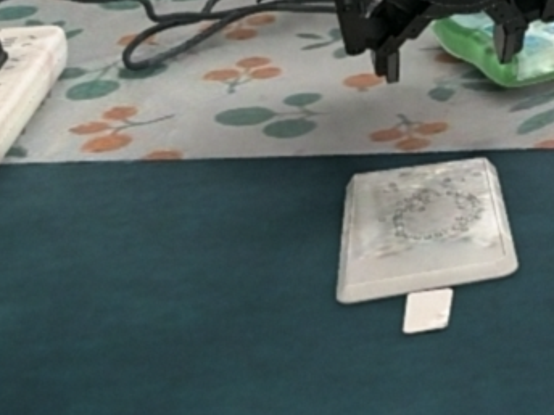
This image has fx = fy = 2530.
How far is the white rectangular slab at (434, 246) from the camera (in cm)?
133.1
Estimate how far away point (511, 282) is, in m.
1.297
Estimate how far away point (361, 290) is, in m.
1.293
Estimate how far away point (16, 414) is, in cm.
121.7
